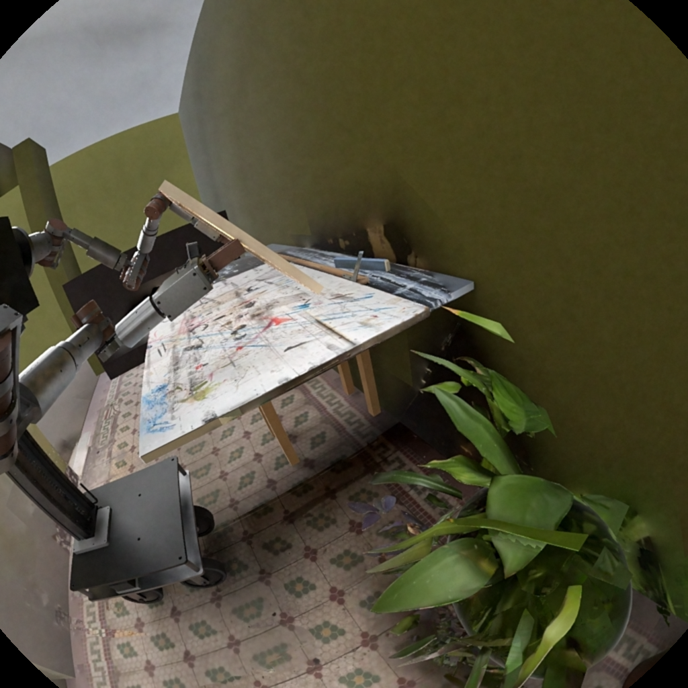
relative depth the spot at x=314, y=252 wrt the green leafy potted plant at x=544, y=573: 1081 mm
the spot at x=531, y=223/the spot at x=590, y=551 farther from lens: The spot at x=531, y=223
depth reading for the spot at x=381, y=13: 455 mm
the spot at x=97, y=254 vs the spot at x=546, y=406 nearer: The spot at x=546, y=406
